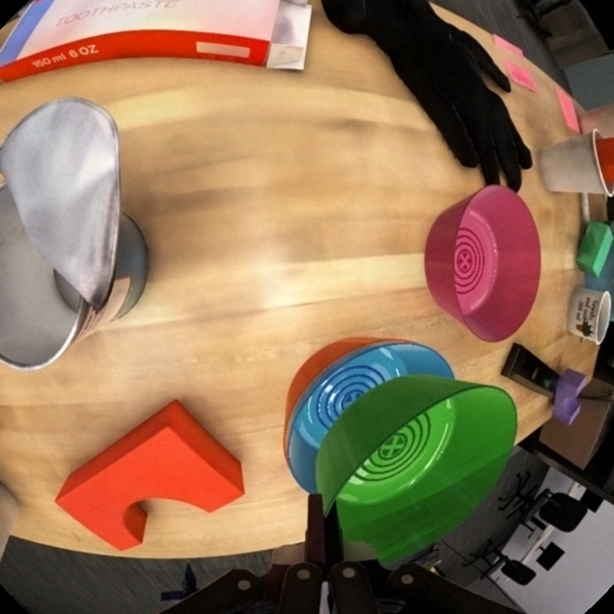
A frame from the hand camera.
Camera-to-point at (x=133, y=320) range? Tell me briefly. -> Estimated at 16.1 centimeters.
Would you say the orange bowl at (x=316, y=362) or the white container at (x=588, y=312) is farther from the camera? Answer in a sentence. -> It would be the white container.
Estimate how far from the lens the red arch block at (x=145, y=458) is. Tell me briefly. -> Looks like 14.1 centimeters.
Not the pixel distance, the real one: how far is the point at (x=228, y=509) from the white container at (x=588, y=312)? Tell me briefly. -> Straight line: 50.8 centimeters.
The point at (x=133, y=320) from the green bowl at (x=406, y=440), distance? Tell me briefly. -> ~18.7 centimeters
I want to know how far the red arch block at (x=145, y=458) is from the black glove at (x=439, y=53). Tell me briefly. -> About 37.9 centimeters apart.
